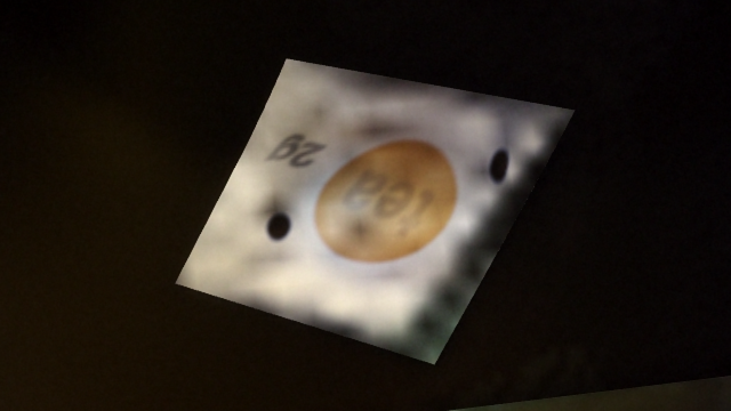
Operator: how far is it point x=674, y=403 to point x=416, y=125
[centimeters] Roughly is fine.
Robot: 12 cm
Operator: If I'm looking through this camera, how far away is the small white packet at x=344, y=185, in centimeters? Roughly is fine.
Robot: 44 cm
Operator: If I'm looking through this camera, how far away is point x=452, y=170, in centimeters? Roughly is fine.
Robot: 45 cm
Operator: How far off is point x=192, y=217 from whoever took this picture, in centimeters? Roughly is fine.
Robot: 44 cm
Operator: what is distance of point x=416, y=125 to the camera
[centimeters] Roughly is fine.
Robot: 45 cm
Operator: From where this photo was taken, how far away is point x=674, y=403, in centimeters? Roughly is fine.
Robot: 39 cm
